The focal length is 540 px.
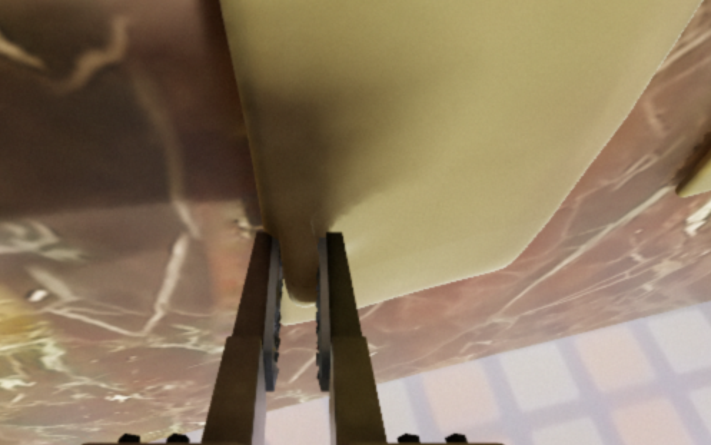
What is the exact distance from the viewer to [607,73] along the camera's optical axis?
0.501 ft

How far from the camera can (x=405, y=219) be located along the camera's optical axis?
186mm

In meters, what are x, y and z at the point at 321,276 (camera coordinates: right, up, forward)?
(-0.009, -0.013, 0.134)

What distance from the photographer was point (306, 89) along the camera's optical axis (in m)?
0.118

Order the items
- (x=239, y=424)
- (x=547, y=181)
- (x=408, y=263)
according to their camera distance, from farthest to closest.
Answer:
(x=408, y=263), (x=547, y=181), (x=239, y=424)

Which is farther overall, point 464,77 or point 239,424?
point 464,77

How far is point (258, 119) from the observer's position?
120mm

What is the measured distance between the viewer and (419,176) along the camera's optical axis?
6.49 inches

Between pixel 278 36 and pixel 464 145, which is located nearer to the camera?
pixel 278 36

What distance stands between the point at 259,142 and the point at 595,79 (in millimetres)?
96

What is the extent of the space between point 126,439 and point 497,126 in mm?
124

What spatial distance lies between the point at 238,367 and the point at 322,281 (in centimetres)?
3.4

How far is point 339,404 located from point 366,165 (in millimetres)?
66

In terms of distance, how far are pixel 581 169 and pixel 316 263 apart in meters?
0.113

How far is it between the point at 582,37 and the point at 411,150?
0.166 feet

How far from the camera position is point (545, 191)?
204mm

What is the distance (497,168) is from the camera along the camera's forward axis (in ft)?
0.584

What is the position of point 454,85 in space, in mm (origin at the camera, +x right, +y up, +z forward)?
(25, 35, 136)

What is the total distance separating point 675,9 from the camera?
139 millimetres

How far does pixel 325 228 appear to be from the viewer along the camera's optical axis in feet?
0.495

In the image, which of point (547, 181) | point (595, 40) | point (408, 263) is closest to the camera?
point (595, 40)

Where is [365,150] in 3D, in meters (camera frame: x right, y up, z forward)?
(0.002, 0.019, 0.139)

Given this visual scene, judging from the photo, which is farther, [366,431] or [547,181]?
[547,181]
